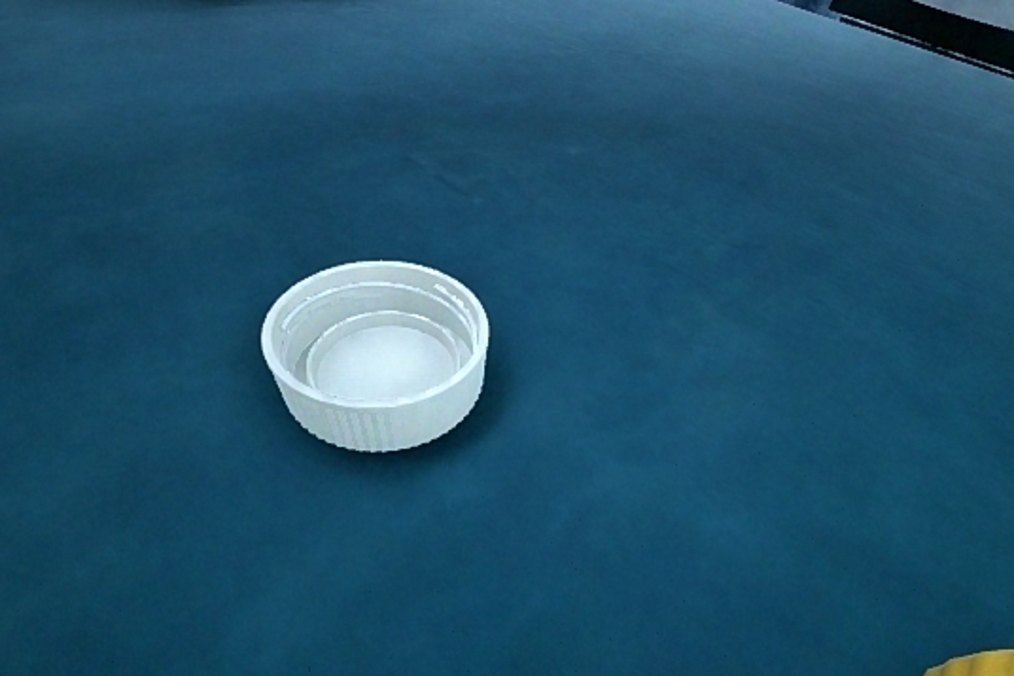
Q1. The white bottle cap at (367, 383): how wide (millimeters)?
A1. 28 millimetres.

